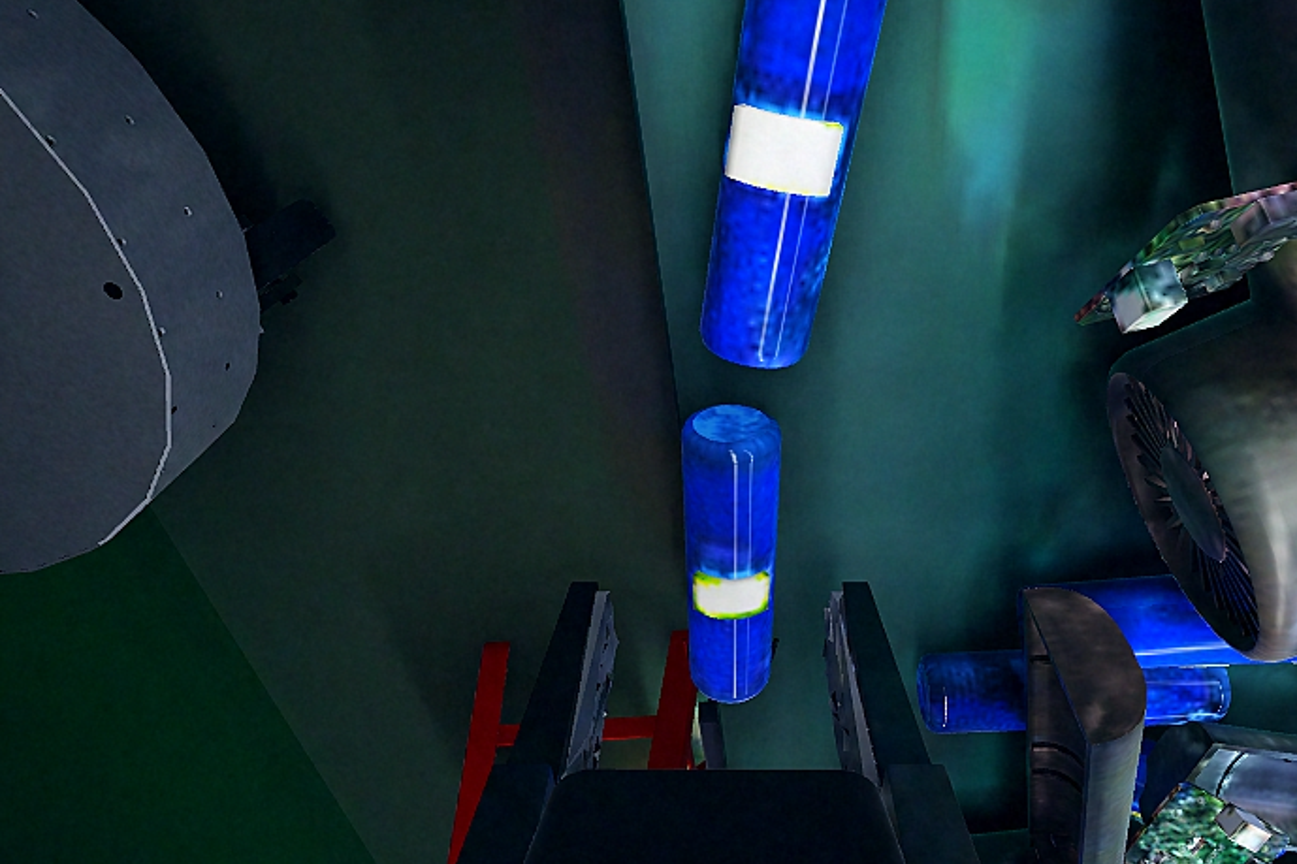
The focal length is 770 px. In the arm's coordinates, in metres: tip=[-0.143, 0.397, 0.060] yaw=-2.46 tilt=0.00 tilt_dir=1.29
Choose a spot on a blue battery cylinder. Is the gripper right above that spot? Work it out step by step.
Blue battery cylinder: pixel (721, 669)
Where the gripper would land: (720, 588)
Gap right in the picture ~ 0.000 m
Gap up in the picture ~ -0.023 m
Picture right, in the arm's axes = (cos(yaw), sin(yaw)) = (cos(-2.46), sin(-2.46)) = (-0.777, -0.630)
Picture up, in the arm's axes = (-sin(yaw), cos(yaw)) = (0.630, -0.777)
Move = gap right * picture right + gap up * picture up = 0.000 * (-0.777, -0.630) + (-0.023) * (0.630, -0.777) = (-0.014, 0.018) m
Goal = tip + move = (-0.143, 0.397) + (-0.014, 0.018) = (-0.157, 0.415) m
Distance to move = sqrt((-0.014)**2 + 0.018**2) = 0.023 m
Lined up (within 0.02 m)? 0.023 >= 0.02, so no
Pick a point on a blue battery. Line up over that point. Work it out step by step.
Blue battery: pixel (804, 144)
Where the gripper would land: (720, 588)
Gap right in the picture ~ 0.011 m
Gap up in the picture ~ 0.075 m
Picture right, in the arm's axes = (cos(yaw), sin(yaw)) = (cos(-2.46), sin(-2.46)) = (-0.777, -0.630)
Picture up, in the arm's axes = (-sin(yaw), cos(yaw)) = (0.630, -0.777)
Move = gap right * picture right + gap up * picture up = 0.011 * (-0.777, -0.630) + 0.075 * (0.630, -0.777) = (0.039, -0.065) m
Goal = tip + move = (-0.143, 0.397) + (0.039, -0.065) = (-0.104, 0.332) m
Distance to move = sqrt(0.039**2 + (-0.065)**2) = 0.076 m
Already lined up (within 0.02 m)? 0.076 >= 0.02, so no
